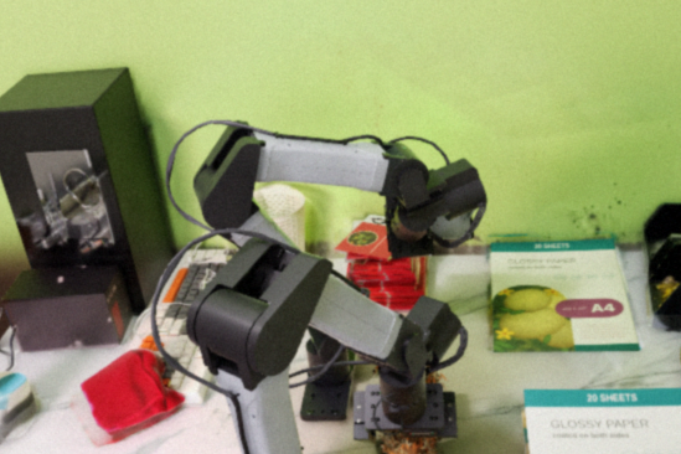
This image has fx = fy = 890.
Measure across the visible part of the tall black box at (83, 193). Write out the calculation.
Physical size ≈ 26.2 cm
Opposite edges: (11, 210), (153, 177)
Size in the image = √((153 - 11)² + (210 - 177)²) = 146 px
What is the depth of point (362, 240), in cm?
154.1
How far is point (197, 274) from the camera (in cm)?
164.0
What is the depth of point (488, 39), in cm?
143.8
